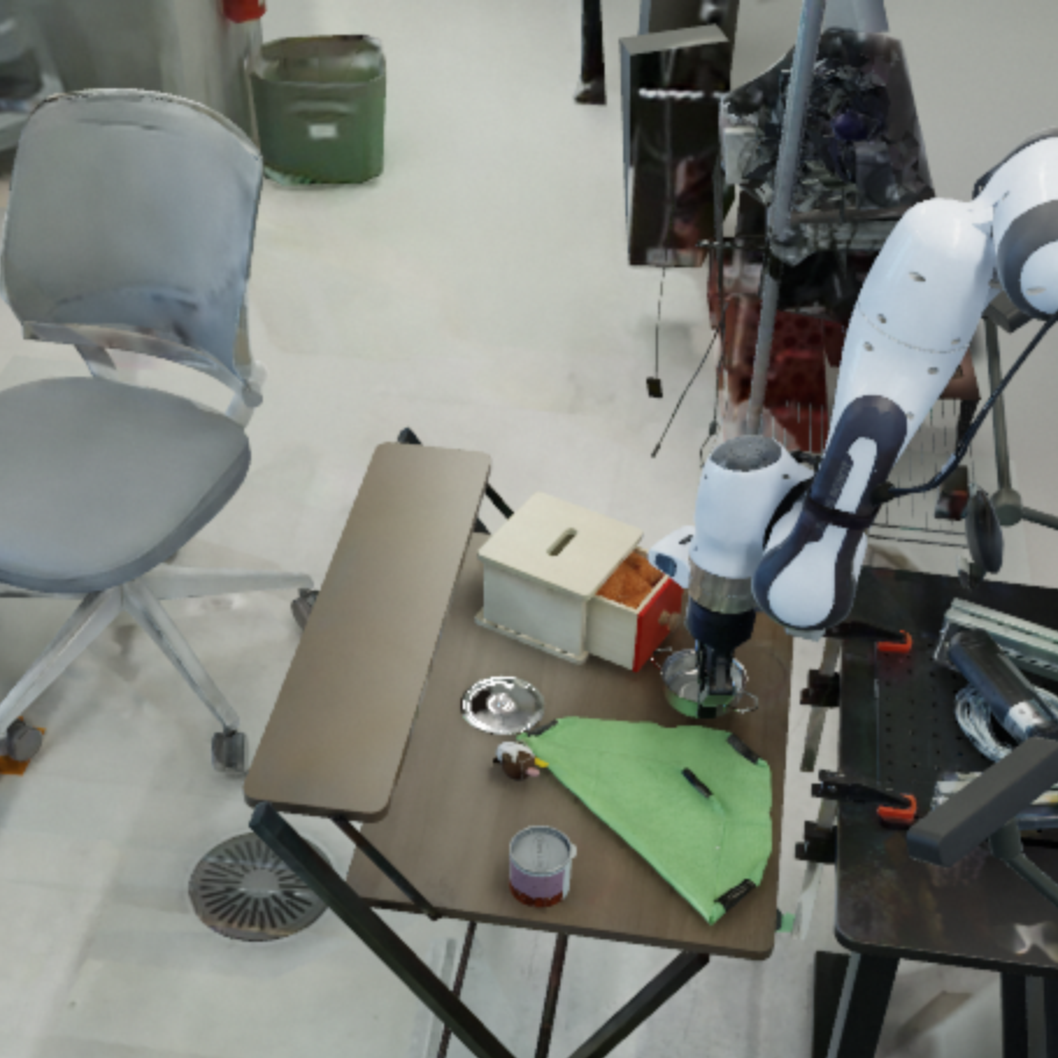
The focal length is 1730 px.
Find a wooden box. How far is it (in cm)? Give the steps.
Pixel: (526, 575)
Endpoints: (553, 653), (604, 516)
Apparent span = √((604 − 553)² + (653 − 516)²) = 146 px
Actual span ≈ 17.8 cm
Depth = focal length × actual span / apparent span = 1730 × 17.8 / 146 = 210.9 cm
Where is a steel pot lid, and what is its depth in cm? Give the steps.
Pixel: (496, 698)
Endpoints: (460, 705), (544, 705)
Apparent span = 544 − 460 = 84 px
Actual span ≈ 9.6 cm
Depth = focal length × actual span / apparent span = 1730 × 9.6 / 84 = 197.7 cm
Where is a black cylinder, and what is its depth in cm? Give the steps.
Pixel: (996, 673)
Endpoints: (976, 748), (1034, 686)
Apparent span = √((1034 − 976)² + (748 − 686)²) = 85 px
Actual span ≈ 9.1 cm
Depth = focal length × actual span / apparent span = 1730 × 9.1 / 85 = 185.2 cm
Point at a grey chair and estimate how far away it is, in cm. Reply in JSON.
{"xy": [49, 510], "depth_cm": 263.9}
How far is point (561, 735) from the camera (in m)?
1.969
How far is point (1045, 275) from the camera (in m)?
1.423
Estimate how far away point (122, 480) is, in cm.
268.9
